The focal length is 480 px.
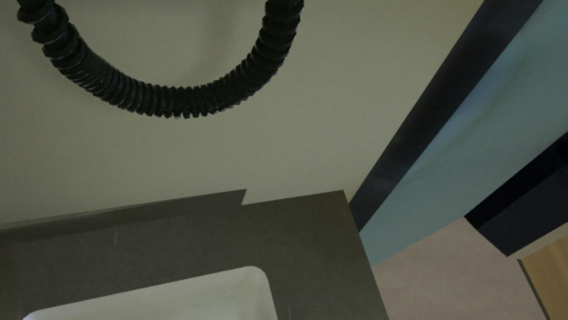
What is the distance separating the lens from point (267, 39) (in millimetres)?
316

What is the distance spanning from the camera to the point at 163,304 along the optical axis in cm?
71.5

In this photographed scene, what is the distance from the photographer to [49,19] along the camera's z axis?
0.269m

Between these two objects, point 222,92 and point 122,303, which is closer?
point 222,92

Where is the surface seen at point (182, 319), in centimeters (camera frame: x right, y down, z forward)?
(-15.7, 24.7, 75.0)

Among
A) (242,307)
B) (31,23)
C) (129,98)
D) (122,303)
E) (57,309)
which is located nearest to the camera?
(31,23)

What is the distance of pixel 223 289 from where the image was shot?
0.734 m

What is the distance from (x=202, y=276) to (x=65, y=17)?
18.66 inches

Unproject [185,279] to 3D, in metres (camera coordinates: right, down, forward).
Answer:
(-0.136, 0.166, 0.672)

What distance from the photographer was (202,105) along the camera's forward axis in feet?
1.184

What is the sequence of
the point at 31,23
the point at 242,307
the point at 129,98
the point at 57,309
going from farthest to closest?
the point at 242,307, the point at 57,309, the point at 129,98, the point at 31,23

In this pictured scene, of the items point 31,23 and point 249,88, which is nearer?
point 31,23

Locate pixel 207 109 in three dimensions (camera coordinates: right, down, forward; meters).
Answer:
(-0.058, -0.038, 0.365)

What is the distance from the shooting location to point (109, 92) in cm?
32.6

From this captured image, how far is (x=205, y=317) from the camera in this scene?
76.0cm

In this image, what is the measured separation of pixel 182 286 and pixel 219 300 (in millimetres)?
94

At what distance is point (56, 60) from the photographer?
298mm

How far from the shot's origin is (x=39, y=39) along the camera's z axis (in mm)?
275

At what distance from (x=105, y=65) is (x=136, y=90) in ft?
0.098

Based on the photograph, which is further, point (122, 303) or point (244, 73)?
point (122, 303)

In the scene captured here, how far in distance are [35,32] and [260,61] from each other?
0.138 m

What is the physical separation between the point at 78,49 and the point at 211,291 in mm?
506

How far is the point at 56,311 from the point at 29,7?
500mm
